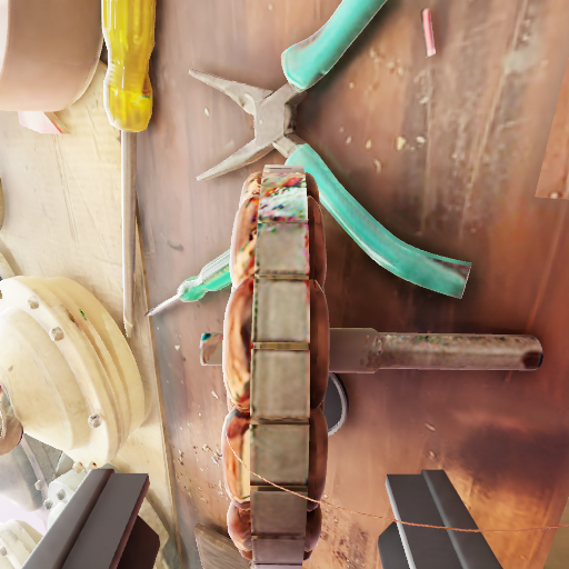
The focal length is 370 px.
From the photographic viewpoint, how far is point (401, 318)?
6.68 inches

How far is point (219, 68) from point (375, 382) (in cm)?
17.7

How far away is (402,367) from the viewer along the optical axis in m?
0.134

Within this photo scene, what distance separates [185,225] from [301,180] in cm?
15.3

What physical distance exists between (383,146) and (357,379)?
0.376 feet

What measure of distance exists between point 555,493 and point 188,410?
238 millimetres

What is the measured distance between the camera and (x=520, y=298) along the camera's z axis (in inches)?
5.51

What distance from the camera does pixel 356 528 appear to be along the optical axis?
0.227 metres

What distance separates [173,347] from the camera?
0.282 m

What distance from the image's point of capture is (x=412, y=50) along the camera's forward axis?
136 millimetres

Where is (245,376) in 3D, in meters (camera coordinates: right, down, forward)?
(-0.008, 0.019, 0.077)

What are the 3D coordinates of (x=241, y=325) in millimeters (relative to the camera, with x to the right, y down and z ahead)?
(-9, 8, 77)

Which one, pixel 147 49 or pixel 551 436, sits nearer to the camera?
pixel 551 436

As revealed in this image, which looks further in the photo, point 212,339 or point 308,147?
point 308,147

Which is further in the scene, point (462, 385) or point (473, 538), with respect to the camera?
point (462, 385)

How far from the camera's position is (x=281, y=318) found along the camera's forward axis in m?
0.075

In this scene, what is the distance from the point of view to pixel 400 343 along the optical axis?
0.435 ft
